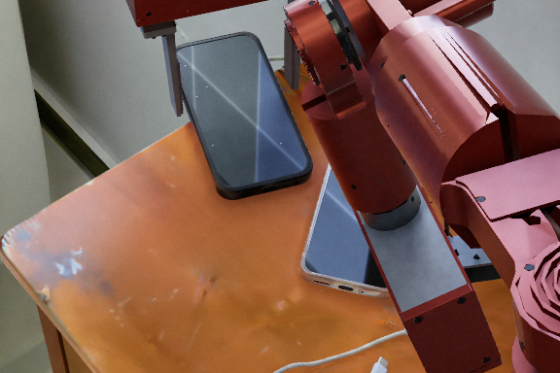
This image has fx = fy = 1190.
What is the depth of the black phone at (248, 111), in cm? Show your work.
Physical span ≈ 8.5 cm
Endpoints: (194, 131), (285, 98)
Apparent span = √((285 - 194)² + (131 - 98)²) = 97 px
Depth = focal length × physical span / apparent span = 1190 × 8.5 / 97 = 104.3 cm
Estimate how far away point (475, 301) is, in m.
0.644
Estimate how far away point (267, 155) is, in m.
0.982
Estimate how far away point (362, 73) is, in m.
0.635
